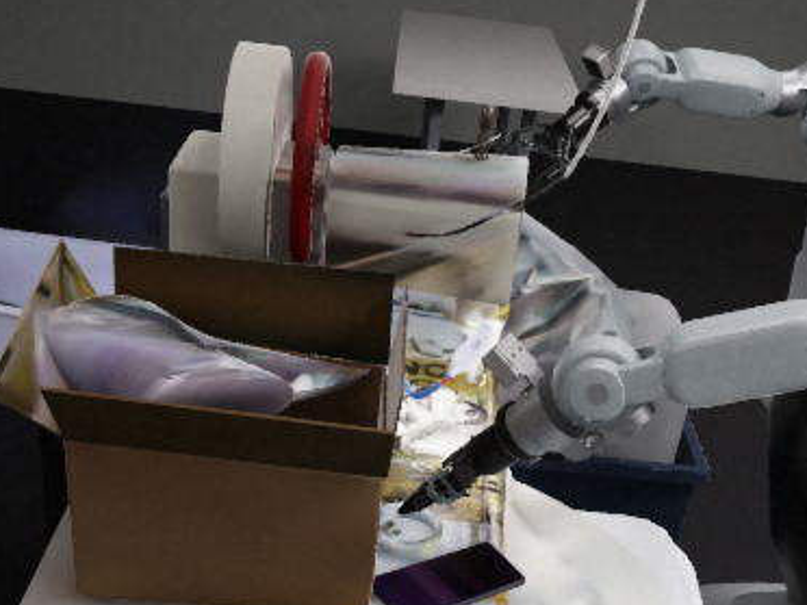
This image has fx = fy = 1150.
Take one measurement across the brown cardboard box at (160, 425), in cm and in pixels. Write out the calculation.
True span ≈ 33.9 cm
Edge pixels: (13, 411), (392, 449)
Span in the image = √((392 − 13)² + (449 − 411)²) = 381 px
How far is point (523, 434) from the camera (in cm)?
117.9
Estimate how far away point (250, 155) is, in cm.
127.0
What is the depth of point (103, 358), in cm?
109.9
